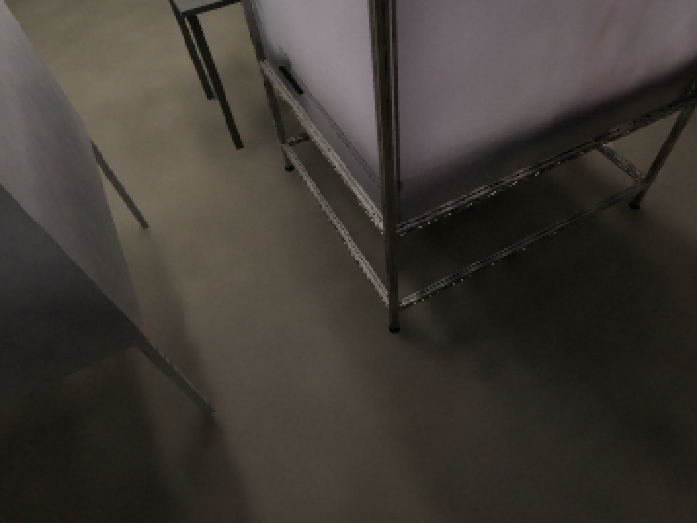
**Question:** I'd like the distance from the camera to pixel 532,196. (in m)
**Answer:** I'd estimate 2.22 meters.

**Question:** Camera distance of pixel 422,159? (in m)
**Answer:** I'd estimate 1.28 meters.

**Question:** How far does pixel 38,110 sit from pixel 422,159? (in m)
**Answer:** roughly 1.02 meters

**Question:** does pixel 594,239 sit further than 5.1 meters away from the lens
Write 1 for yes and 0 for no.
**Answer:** 0

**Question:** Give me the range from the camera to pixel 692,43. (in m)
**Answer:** Maybe 1.47 meters.

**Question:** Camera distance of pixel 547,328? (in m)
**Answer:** Estimated at 1.79 meters.

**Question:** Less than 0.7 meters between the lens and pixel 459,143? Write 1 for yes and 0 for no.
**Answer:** 0

